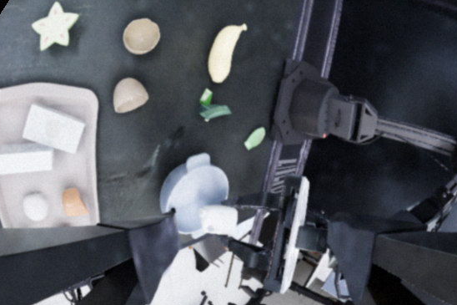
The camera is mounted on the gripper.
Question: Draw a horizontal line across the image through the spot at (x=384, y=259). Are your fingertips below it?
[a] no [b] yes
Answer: [a]

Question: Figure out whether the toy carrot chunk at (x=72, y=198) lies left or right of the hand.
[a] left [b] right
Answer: [a]

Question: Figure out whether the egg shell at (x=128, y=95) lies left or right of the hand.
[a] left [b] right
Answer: [a]

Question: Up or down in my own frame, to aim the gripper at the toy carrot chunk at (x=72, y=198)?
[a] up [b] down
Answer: [b]

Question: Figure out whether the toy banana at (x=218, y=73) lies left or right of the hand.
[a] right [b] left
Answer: [b]

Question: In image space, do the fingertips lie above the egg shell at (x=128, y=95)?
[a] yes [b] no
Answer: [b]

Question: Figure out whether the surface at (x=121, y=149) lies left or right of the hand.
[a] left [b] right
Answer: [a]

